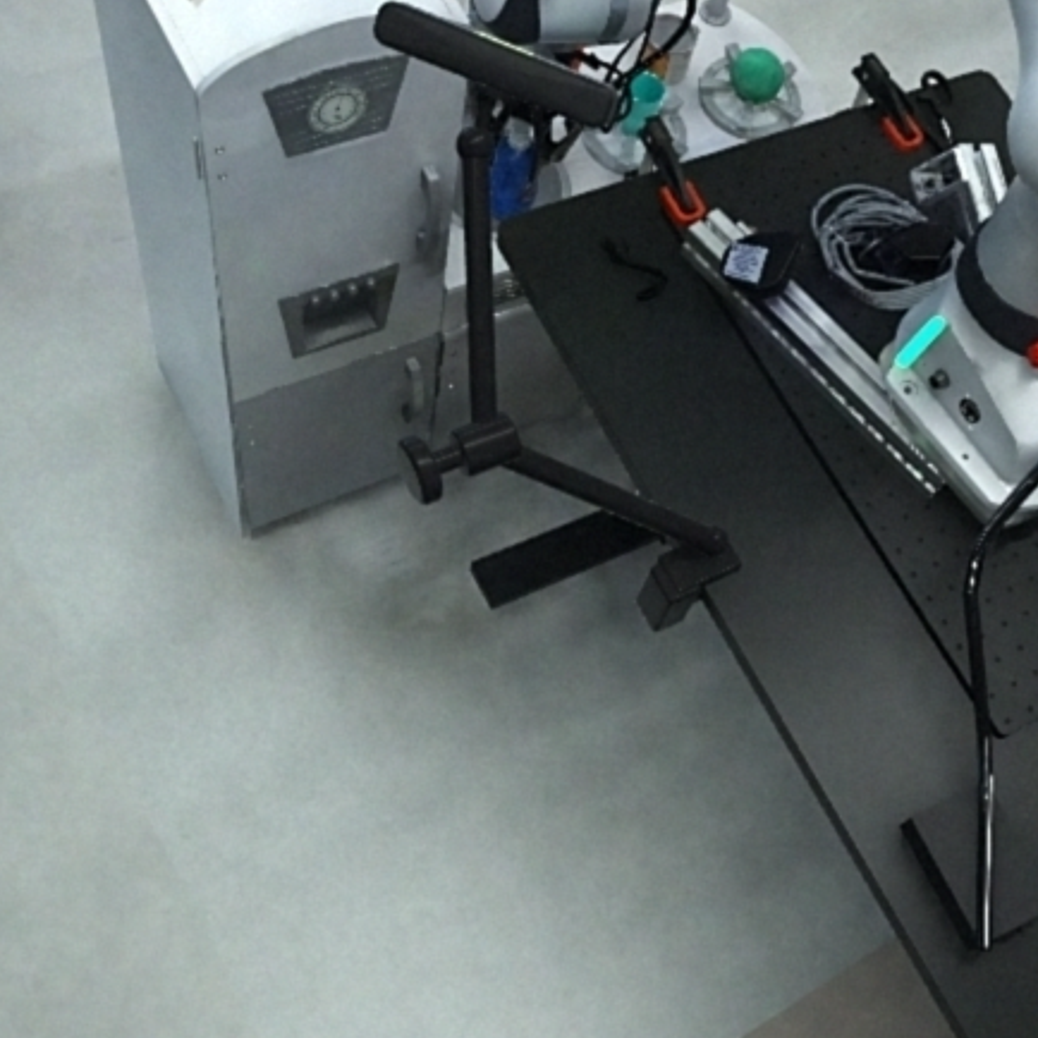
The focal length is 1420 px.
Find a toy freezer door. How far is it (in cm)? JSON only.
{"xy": [300, 443], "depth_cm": 172.8}
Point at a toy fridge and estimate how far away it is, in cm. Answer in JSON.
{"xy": [338, 288], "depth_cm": 148.1}
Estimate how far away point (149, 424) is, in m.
1.943
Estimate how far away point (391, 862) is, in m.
1.764
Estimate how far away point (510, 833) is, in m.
1.808
